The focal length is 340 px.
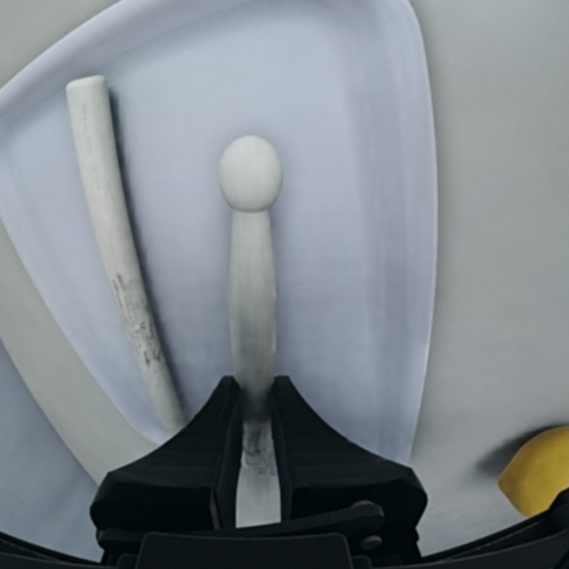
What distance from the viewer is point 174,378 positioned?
0.595ft

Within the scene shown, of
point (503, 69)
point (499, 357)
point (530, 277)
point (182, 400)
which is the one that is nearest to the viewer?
point (503, 69)

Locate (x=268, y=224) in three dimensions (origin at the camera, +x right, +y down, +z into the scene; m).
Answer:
(-0.004, -0.014, 0.079)

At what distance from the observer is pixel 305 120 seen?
0.288 ft

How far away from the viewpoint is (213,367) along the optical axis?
0.164 meters

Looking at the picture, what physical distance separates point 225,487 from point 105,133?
0.106m

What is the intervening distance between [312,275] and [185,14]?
0.093 m

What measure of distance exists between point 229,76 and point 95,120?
0.141 ft

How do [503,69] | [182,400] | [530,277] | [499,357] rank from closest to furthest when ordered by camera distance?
[503,69]
[530,277]
[499,357]
[182,400]

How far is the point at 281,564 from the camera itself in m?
0.026

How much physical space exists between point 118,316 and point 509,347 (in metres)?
0.183

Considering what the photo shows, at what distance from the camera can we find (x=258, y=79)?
0.273 feet

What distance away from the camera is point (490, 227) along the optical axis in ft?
0.306

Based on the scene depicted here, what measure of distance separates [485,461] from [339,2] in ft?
0.762

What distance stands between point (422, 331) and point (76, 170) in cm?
14.5

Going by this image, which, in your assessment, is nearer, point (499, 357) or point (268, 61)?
point (268, 61)

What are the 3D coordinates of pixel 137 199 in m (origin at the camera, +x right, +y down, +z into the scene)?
(-0.055, -0.032, 0.117)

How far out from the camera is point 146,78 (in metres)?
0.089

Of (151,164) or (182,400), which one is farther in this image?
(182,400)

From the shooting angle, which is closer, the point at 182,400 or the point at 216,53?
the point at 216,53

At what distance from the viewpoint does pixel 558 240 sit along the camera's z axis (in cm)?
8.7

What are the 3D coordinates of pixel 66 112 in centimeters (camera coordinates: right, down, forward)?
(-8.3, -6.7, 10.1)

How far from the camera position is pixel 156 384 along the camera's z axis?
15.6 cm
